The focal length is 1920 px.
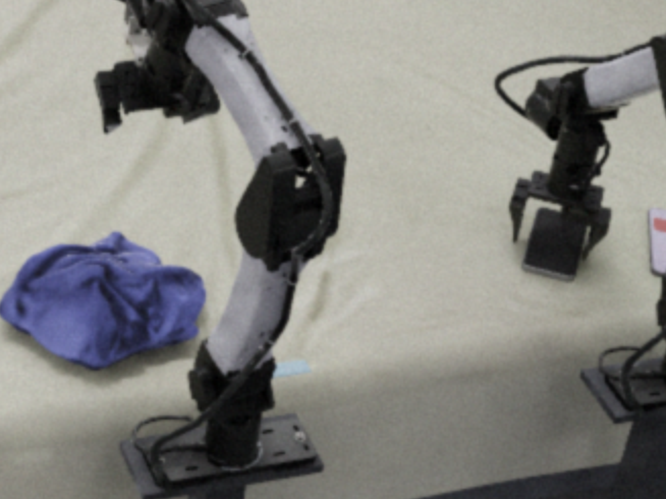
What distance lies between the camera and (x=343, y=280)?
2594 millimetres

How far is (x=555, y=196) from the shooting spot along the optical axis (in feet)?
8.65

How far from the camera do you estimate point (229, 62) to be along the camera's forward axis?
2000 mm

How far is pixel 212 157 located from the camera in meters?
2.78

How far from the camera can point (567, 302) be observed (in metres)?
2.62

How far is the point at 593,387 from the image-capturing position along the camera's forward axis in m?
2.46

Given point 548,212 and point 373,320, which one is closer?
point 373,320

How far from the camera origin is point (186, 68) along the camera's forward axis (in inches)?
82.32

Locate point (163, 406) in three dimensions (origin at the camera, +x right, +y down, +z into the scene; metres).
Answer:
(-0.207, 0.193, 2.352)

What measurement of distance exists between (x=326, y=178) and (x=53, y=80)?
3.357 ft

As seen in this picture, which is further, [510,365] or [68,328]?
[510,365]

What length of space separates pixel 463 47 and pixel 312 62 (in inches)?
10.61

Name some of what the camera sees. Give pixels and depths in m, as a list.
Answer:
- black phone (544, 249): 2.697 m
- blue shirt (51, 306): 2.381 m

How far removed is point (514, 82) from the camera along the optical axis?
10.111 ft

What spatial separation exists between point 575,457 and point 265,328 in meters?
0.73

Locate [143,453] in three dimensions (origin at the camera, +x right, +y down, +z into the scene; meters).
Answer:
(-0.221, 0.238, 2.236)

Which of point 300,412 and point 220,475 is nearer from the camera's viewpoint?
point 220,475

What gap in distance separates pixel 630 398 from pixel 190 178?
28.13 inches
